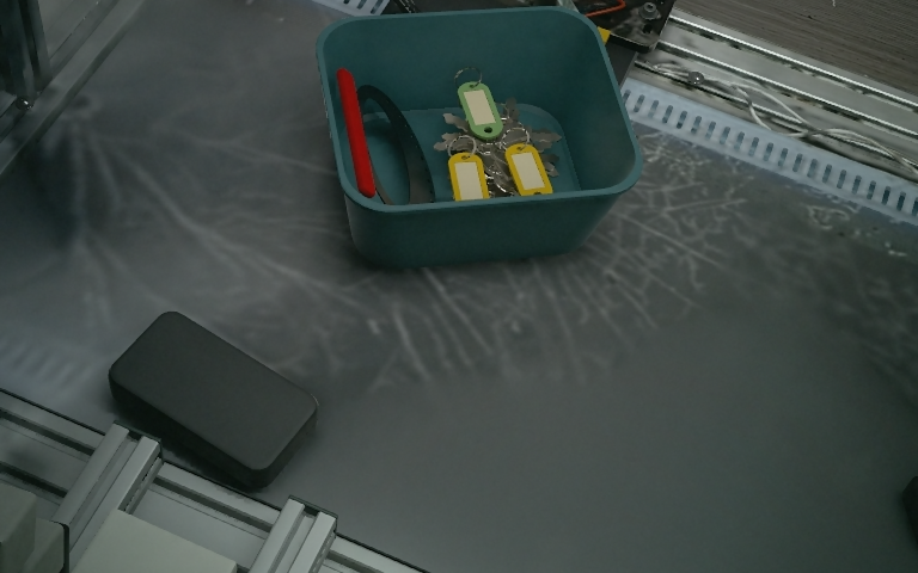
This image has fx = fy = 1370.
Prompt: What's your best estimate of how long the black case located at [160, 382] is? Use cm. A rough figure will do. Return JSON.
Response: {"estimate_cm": 12}

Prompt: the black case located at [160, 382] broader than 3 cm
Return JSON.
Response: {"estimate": true}

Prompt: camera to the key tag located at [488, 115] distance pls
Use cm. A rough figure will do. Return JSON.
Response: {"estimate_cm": 91}

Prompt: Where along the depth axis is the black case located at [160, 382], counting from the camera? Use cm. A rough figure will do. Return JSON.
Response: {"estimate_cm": 80}

